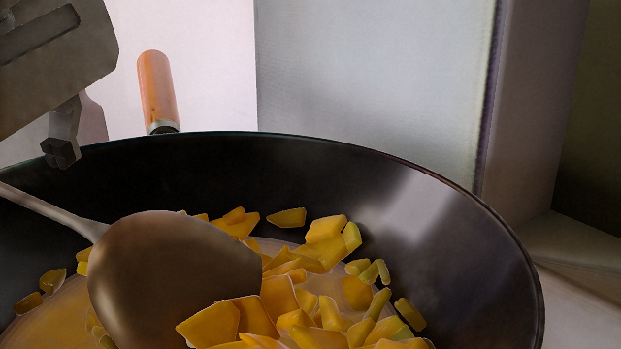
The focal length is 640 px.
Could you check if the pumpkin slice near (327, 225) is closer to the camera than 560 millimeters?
yes

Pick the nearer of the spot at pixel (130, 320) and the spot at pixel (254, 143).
the spot at pixel (130, 320)

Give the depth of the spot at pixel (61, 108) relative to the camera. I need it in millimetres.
403 millimeters

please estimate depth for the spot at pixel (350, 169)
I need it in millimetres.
467 millimeters

